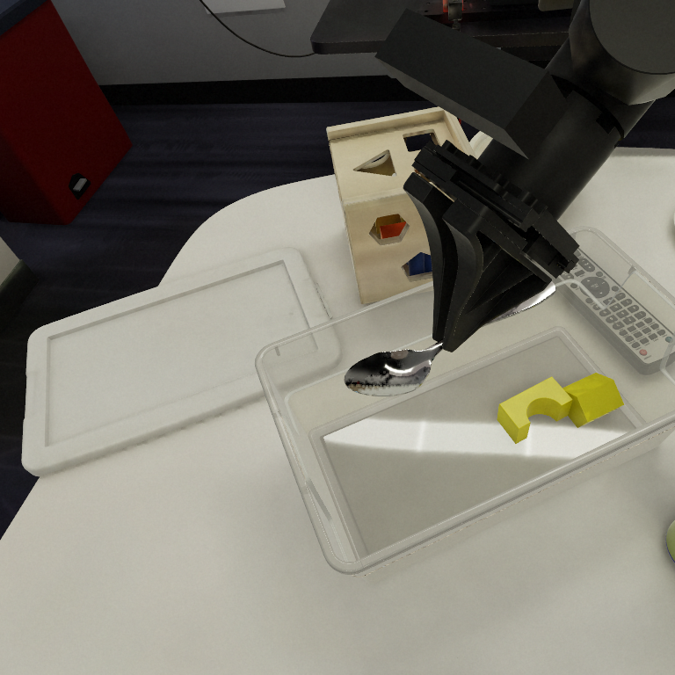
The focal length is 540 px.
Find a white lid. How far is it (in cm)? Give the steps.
Position in the image: (163, 371)
Edges: (25, 406), (326, 302)
Apparent span = sqrt((326 - 25)^2 + (406 - 302)^2) = 318 px
Physical span ≈ 33.5 cm
Depth = focal length * physical span / apparent span = 540 * 33.5 / 318 = 56.9 cm
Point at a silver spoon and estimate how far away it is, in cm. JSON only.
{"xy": [385, 374], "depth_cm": 36.1}
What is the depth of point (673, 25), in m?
0.202
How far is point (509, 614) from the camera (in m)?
0.413
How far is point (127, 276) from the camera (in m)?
1.820
